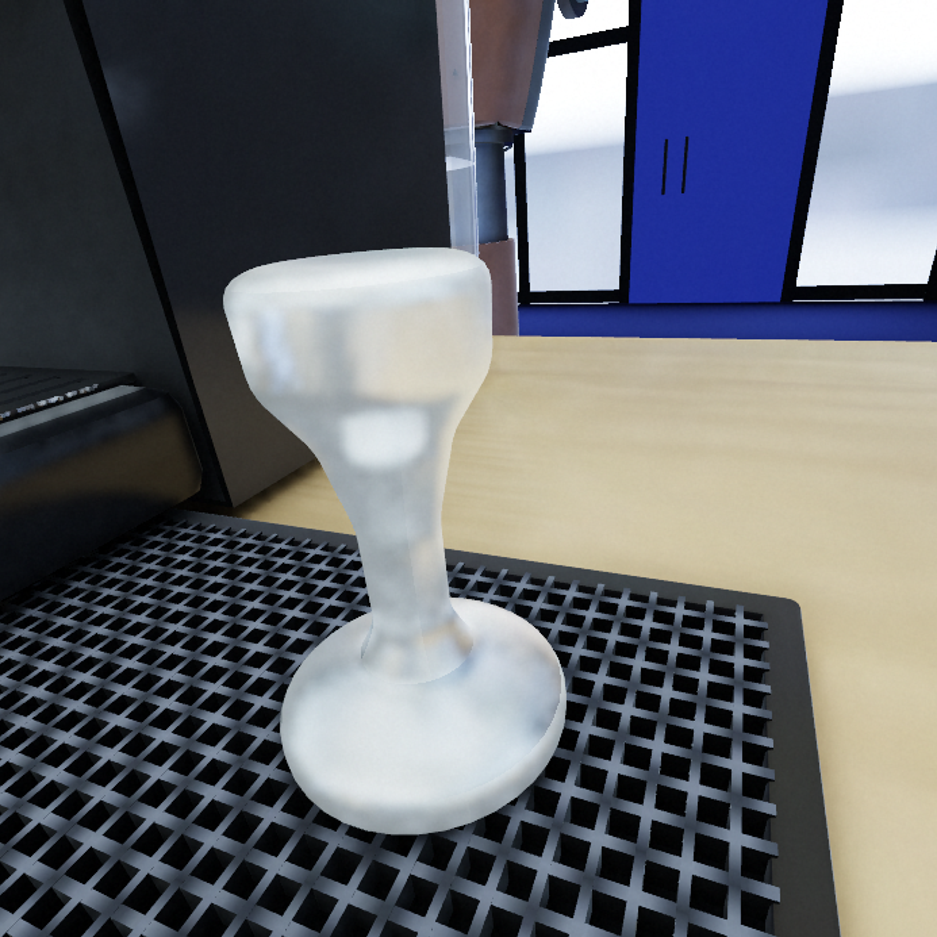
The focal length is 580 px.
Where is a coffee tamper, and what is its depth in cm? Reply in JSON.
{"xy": [399, 390], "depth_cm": 6.4}
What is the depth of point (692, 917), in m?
0.074
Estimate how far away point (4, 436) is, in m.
0.144
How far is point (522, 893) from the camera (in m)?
0.083
